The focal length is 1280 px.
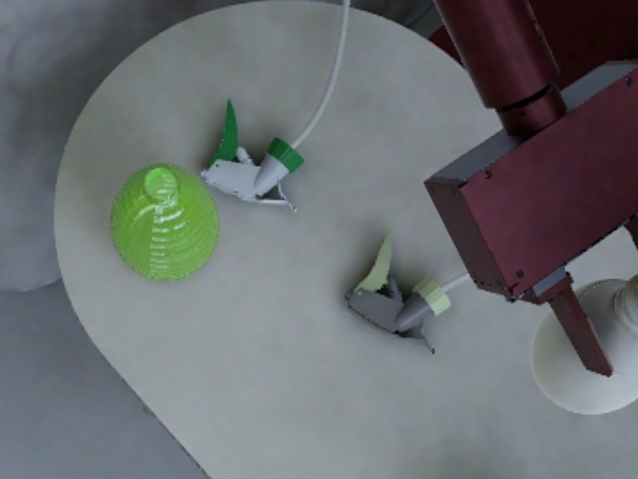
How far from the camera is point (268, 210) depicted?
1.053 metres

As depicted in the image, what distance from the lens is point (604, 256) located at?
3.485 ft

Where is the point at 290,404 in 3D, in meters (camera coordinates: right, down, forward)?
(-0.022, 0.129, 0.996)

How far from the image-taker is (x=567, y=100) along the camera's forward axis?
733mm

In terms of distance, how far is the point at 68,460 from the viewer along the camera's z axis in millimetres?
1370

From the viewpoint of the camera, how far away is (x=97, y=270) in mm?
1022

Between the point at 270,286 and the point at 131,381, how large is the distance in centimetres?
13.4

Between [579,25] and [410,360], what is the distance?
49.7 cm

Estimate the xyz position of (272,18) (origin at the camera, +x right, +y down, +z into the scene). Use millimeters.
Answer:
(-41, -194, 1118)

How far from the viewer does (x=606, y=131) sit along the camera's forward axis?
0.722 meters

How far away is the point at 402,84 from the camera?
110.5 centimetres

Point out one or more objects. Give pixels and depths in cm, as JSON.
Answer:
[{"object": "clear bright green ribbed bottle", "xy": [149, 215], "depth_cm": 92.3}]

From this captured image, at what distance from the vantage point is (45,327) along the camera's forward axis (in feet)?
4.659
